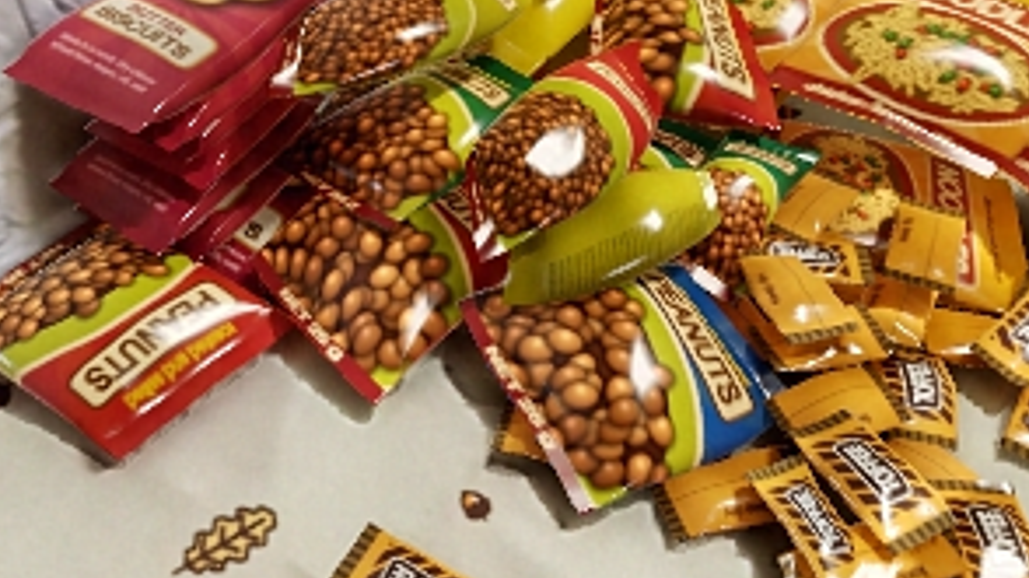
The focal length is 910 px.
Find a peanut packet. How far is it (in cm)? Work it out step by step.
Pixel: (131, 317)
Endpoints: (56, 412), (177, 252)
Apparent size = √((177 − 56)² + (412 − 252)²) = 201 px
Physical size ≈ 7.5 cm
Distance = focal length × physical size / apparent size = 910 × 7.5 / 201 = 34.0 cm
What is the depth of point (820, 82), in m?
0.381
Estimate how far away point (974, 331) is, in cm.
35.3
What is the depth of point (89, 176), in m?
0.362
